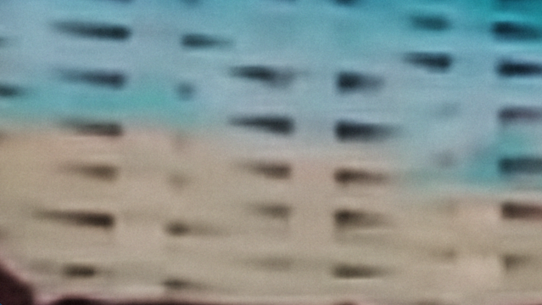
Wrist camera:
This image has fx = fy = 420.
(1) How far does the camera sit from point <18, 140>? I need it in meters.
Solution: 0.081
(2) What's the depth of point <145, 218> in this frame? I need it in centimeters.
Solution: 7.8
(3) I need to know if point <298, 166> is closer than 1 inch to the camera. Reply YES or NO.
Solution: NO.
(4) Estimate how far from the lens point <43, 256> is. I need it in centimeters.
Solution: 7.8
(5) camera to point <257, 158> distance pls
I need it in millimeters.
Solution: 79
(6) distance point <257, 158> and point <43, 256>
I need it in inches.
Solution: 1.7
